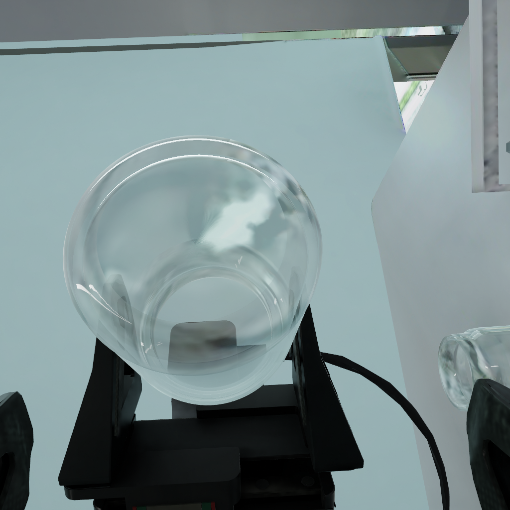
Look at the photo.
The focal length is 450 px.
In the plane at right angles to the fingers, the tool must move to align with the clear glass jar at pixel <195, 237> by 0.6 inches left and 0.7 inches up.
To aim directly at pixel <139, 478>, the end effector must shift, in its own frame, down.
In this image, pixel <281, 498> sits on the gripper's right.
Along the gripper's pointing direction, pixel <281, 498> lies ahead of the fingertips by 2.2 inches.
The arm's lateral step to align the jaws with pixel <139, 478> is 1.7 inches left.
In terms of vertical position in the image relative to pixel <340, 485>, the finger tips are further up.
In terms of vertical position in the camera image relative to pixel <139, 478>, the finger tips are further up.
